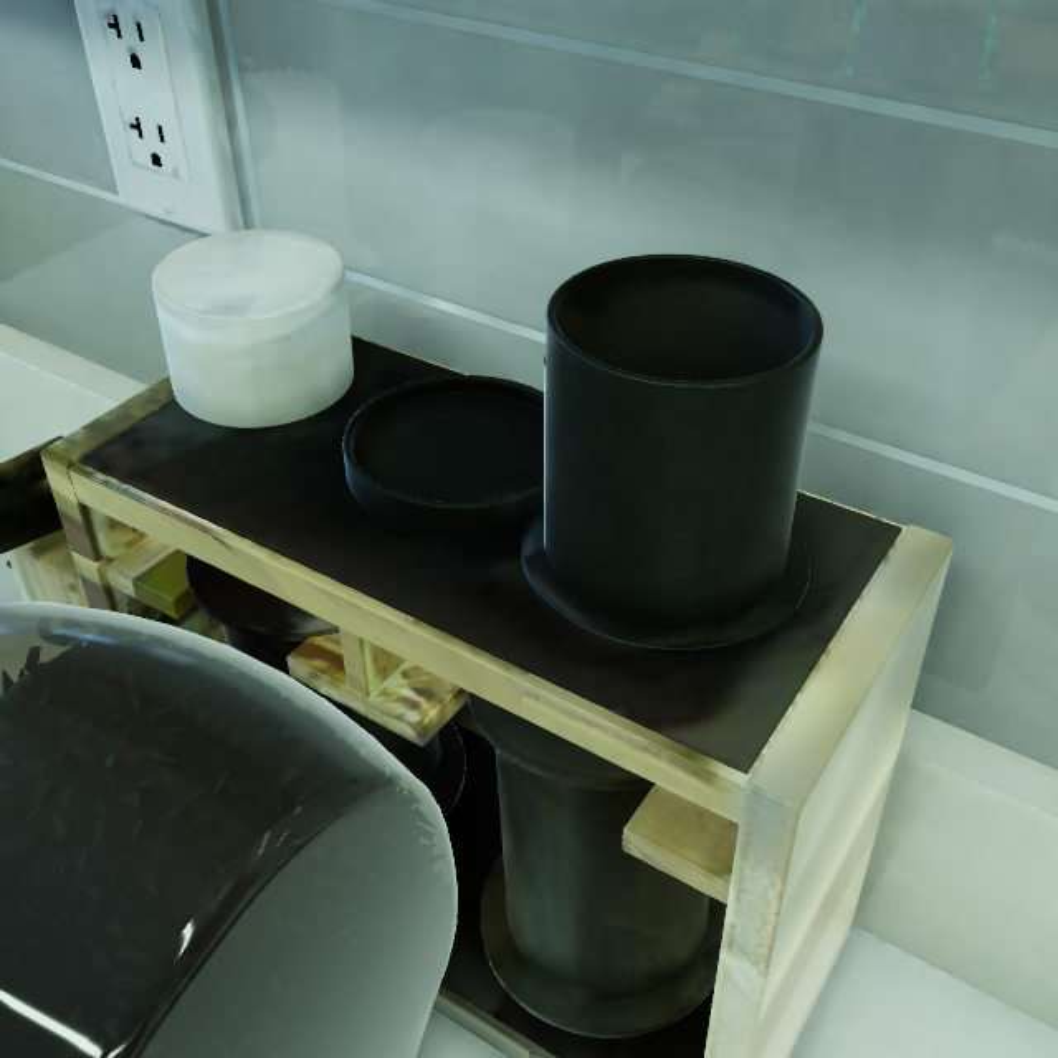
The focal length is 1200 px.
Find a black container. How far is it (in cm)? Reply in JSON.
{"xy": [675, 480], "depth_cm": 28.6}
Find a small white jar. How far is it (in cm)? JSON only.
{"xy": [262, 339], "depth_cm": 37.6}
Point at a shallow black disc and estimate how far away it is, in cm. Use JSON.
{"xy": [493, 427], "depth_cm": 38.7}
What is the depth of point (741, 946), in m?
0.314
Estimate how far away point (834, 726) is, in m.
0.293
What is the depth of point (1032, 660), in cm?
38.6
